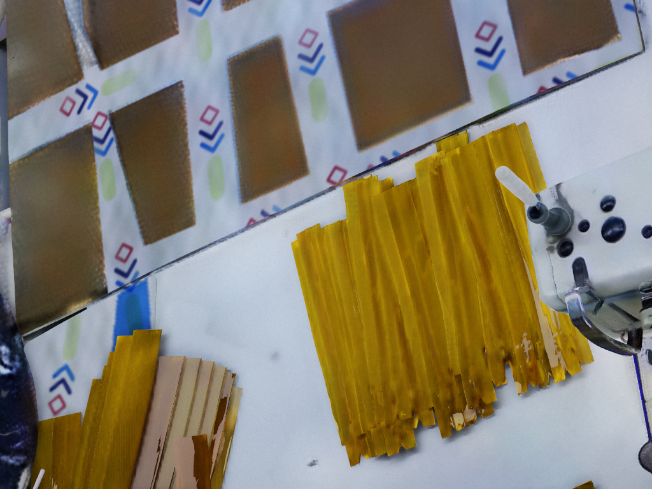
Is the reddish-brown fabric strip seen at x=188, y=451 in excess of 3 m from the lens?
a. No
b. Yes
a. No

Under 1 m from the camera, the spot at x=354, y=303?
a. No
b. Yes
a. No

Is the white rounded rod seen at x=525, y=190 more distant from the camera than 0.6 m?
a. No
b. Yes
b. Yes

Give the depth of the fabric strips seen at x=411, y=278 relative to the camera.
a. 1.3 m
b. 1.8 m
b. 1.8 m

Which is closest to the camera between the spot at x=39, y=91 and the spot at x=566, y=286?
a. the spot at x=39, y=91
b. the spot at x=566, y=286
b. the spot at x=566, y=286

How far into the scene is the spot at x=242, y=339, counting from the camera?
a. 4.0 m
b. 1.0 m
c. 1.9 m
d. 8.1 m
c. 1.9 m

